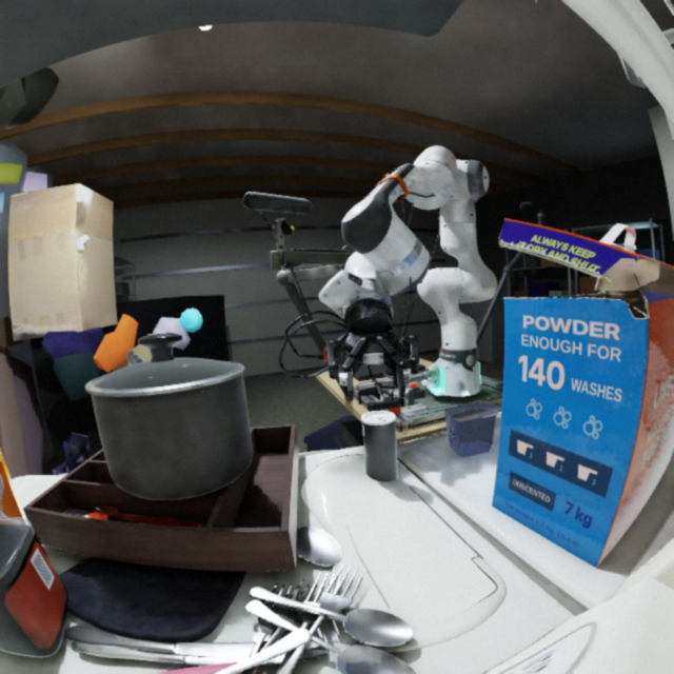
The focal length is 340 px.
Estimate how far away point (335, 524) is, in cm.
33.9
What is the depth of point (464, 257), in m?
0.924
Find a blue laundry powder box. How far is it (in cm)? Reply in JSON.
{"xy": [600, 416], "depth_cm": 22.4}
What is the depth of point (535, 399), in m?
0.293
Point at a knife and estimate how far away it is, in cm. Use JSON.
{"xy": [229, 650], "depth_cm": 17.3}
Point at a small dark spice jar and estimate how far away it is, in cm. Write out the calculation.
Location: (377, 447)
Endpoints: (378, 410), (381, 481)
Span in pixels = √((381 − 378)² + (481 − 410)²) = 71 px
Actual span ≈ 9.3 cm
Depth = focal length × actual span / span in pixels = 340 × 9.3 / 71 = 44.5 cm
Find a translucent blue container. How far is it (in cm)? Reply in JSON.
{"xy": [476, 421], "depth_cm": 46.9}
